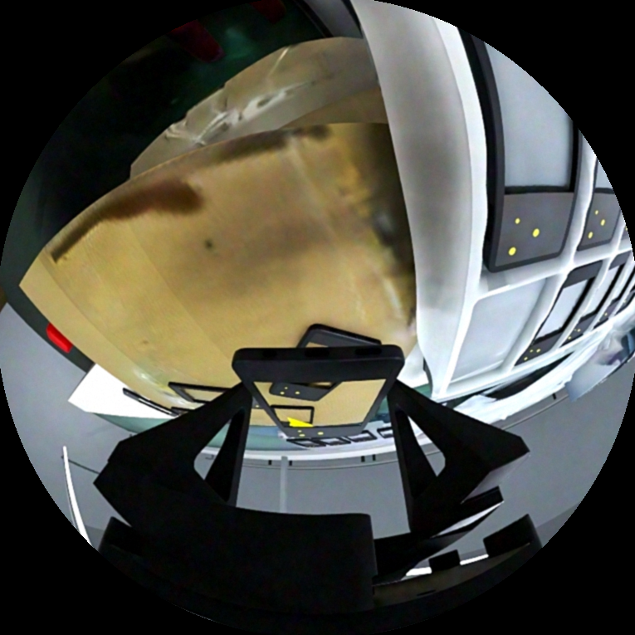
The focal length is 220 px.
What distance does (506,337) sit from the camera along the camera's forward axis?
6.39 inches

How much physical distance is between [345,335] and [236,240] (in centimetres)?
11.7

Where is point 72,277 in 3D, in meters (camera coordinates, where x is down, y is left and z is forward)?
(-0.042, 0.262, 0.129)

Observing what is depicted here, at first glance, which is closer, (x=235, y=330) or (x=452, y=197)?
(x=452, y=197)

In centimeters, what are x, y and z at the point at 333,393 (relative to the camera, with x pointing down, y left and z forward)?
(10.8, -2.3, 30.5)

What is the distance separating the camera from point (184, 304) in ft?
0.545

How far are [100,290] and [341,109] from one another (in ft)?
1.754

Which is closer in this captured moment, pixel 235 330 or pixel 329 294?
pixel 329 294

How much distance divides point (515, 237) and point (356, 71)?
50.5cm

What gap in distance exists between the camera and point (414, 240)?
96mm

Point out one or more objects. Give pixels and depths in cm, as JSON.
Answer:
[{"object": "white compartment tray", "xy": [485, 280], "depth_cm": 10.3}]

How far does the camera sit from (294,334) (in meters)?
0.198

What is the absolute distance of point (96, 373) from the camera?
337 mm

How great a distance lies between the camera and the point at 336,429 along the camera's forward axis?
0.579 ft

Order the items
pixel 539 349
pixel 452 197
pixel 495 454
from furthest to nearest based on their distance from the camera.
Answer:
pixel 539 349, pixel 452 197, pixel 495 454

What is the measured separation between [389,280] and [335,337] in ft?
0.225

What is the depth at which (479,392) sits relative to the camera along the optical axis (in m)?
0.368

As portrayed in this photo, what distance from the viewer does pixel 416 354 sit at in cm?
23.9
